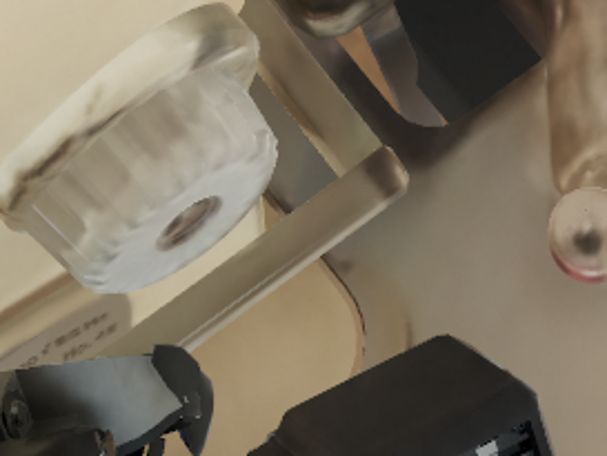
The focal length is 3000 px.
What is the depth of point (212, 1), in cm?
50.8
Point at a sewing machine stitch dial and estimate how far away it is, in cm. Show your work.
Position in the image: (187, 136)
Edge pixels: (62, 266), (257, 110)
Span in the image = sqrt((257 - 62)**2 + (266 - 110)**2) = 250 px
Actual span ~ 4.2 cm
Distance from the camera = focal length * actual span / span in the image = 3000 * 4.2 / 250 = 50.4 cm
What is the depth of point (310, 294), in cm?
64.7
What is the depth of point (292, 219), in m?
0.59
